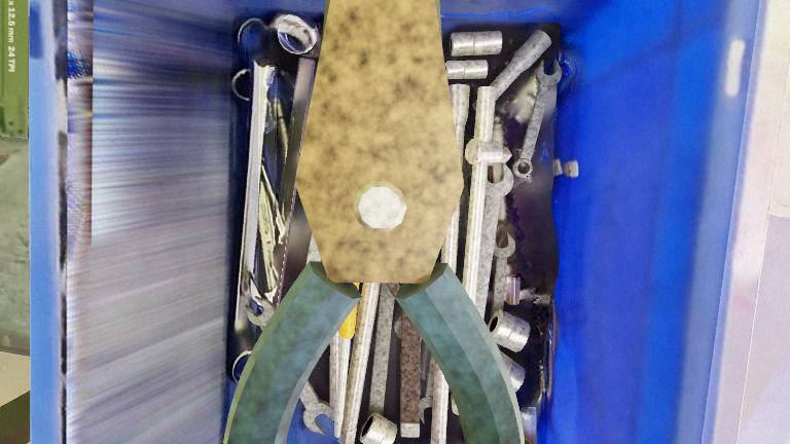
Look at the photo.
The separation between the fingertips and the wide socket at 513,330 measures 23.4cm.
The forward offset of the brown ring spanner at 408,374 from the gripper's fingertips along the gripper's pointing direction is 19.9cm.
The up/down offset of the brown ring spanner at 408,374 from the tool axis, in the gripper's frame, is 13.3cm down.
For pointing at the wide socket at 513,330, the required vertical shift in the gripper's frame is down.
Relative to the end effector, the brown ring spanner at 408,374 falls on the right.
